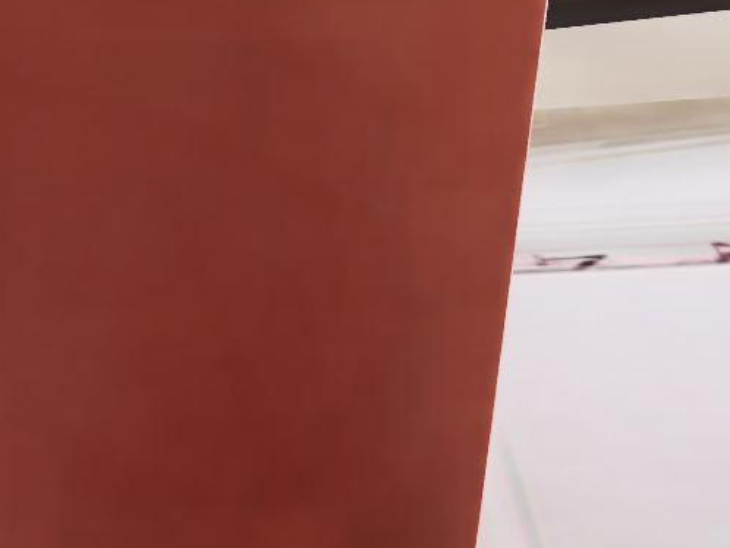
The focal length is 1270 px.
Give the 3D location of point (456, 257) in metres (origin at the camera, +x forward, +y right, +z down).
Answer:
(0.070, 0.005, -0.001)

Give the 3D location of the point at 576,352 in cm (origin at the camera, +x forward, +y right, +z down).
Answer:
(43.9, 7.1, 2.7)

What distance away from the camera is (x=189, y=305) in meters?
0.07

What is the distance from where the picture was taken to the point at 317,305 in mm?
70

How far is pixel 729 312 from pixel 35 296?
41.7 cm

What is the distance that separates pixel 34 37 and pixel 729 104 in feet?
1.91

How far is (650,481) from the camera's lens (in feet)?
1.25

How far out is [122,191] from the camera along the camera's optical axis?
0.221 ft

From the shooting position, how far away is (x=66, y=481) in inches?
2.90

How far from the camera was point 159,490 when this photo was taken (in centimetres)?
7.4

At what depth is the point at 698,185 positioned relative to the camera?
1.786ft

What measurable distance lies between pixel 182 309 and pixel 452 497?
0.065 feet

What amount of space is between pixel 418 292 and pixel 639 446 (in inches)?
13.30

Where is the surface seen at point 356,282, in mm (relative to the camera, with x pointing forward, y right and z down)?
(70, 0, 0)

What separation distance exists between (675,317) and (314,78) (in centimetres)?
40.8

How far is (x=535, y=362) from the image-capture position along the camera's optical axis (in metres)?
0.43

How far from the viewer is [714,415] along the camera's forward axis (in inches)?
16.07
